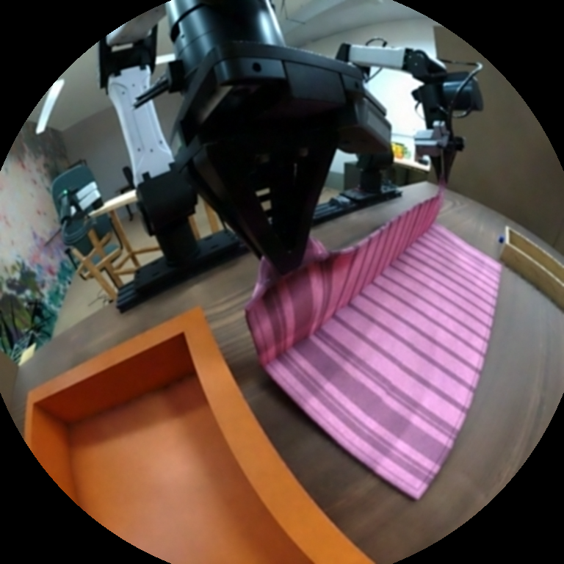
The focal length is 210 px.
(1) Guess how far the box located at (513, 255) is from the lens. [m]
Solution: 0.245
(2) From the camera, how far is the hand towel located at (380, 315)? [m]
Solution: 0.226
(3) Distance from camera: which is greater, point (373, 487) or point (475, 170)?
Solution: point (475, 170)
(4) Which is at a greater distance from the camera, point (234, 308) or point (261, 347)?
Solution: point (234, 308)
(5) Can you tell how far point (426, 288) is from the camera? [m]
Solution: 0.250
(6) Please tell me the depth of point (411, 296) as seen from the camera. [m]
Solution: 0.243
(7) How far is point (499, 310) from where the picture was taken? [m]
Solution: 0.196
